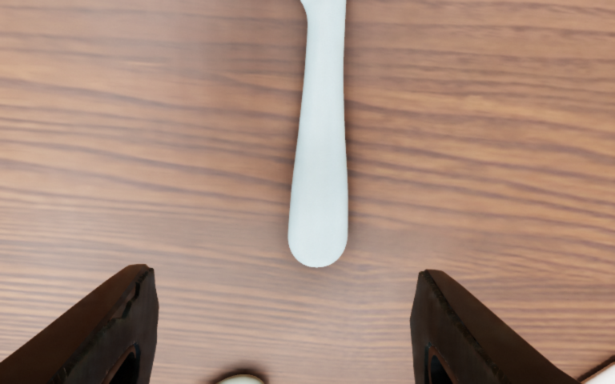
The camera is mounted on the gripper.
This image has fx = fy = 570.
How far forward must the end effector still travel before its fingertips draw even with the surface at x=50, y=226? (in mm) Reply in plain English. The gripper's remaining advance to be level with the surface at x=50, y=226 is 96 millimetres.
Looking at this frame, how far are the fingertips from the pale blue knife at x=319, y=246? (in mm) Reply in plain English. Distance from the claw tips to the pale blue knife at x=319, y=246 is estimated at 106 millimetres.
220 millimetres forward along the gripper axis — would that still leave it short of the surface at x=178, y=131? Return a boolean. False
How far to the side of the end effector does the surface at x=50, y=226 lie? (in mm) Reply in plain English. The TCP must translate sideways to align with the surface at x=50, y=226, by 91 millimetres left.
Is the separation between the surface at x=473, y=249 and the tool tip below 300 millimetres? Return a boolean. True
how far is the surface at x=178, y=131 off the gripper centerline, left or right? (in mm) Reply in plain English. The off-center distance of the surface at x=178, y=131 from the gripper centerline is 39 millimetres left.
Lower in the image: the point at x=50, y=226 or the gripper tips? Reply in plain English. In the image, the gripper tips appear lower than the point at x=50, y=226.
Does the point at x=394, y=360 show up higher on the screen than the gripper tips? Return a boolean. False.
